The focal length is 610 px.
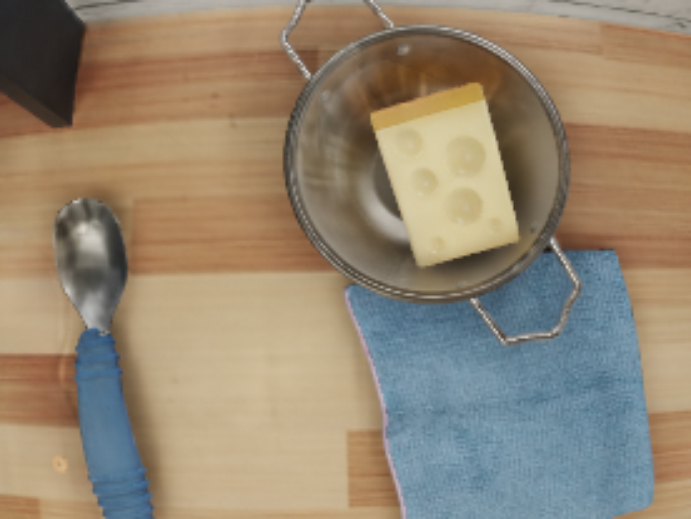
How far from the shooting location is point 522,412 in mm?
213

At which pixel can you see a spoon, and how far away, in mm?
(103, 279), 225 mm

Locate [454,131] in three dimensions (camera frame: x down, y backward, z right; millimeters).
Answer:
(-41, -193, 35)

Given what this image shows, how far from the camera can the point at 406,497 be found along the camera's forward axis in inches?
8.29

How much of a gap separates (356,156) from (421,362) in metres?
0.08

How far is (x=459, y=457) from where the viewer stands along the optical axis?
8.33 inches

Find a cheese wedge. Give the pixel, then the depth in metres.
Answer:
[446,141], 0.195 metres

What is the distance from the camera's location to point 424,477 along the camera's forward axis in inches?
8.32

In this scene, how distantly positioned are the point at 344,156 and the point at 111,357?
113mm

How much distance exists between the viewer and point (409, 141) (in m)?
0.20

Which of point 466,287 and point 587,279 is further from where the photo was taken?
point 587,279

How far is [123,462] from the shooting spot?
20.6cm

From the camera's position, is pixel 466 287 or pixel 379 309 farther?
pixel 379 309

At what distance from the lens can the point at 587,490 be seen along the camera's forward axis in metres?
0.21

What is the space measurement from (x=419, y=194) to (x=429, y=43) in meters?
0.06

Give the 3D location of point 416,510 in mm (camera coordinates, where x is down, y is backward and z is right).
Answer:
(91, -210, 25)

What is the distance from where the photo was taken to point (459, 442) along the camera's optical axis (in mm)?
212

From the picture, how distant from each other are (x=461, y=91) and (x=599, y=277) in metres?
0.09

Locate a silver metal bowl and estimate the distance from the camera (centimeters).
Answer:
(366,71), 21.5 centimeters
